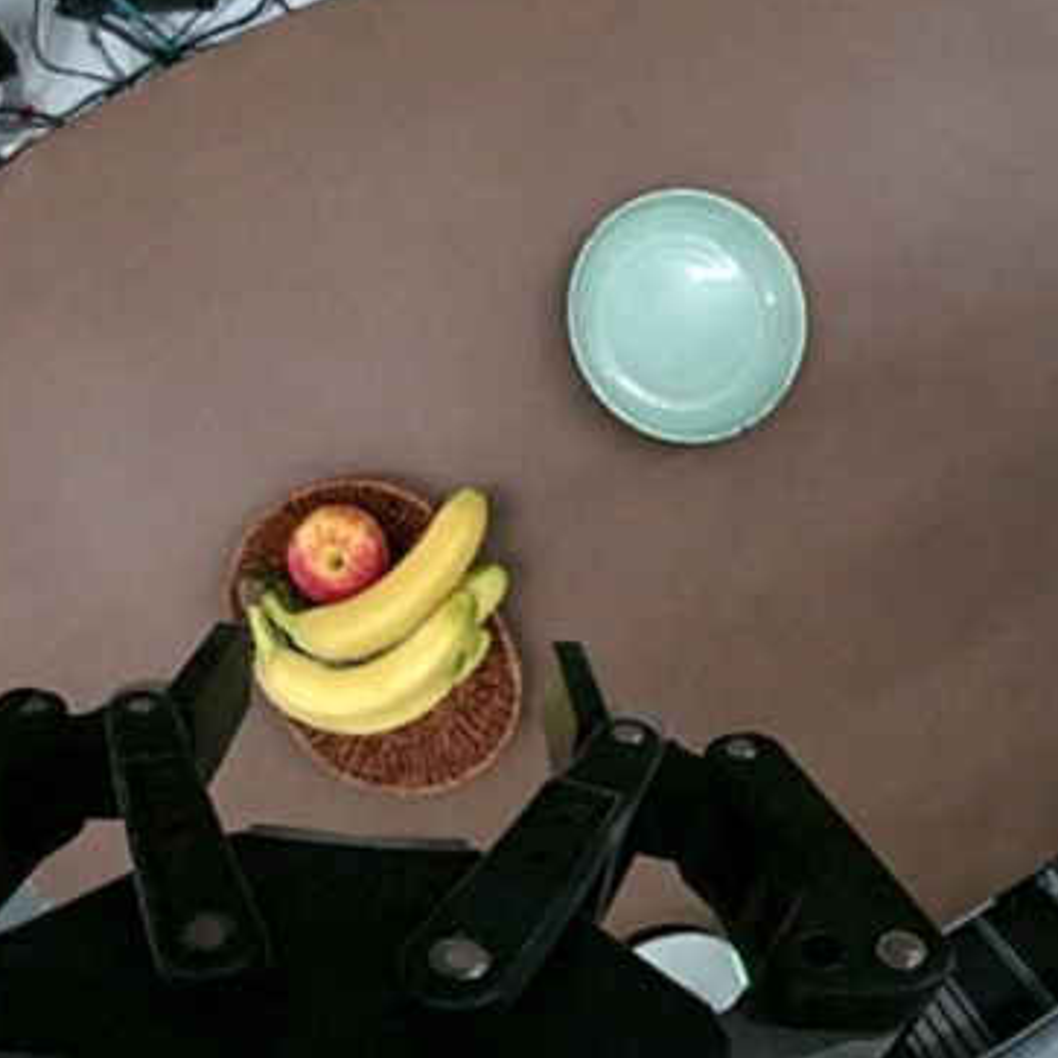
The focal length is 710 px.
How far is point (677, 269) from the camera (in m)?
0.542
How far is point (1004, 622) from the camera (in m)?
0.545
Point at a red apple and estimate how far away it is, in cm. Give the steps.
Position in the image: (339, 552)
Opposite edges: (291, 575), (381, 530)
Size in the image = √((381 − 291)² + (575 − 530)²) = 101 px
Real size ≈ 7.4 cm
Depth = focal length × real size ÷ size in the image = 710 × 7.4 ÷ 101 = 52.0 cm
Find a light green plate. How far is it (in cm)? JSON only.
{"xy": [715, 281], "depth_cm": 54.1}
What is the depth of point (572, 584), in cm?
57.0
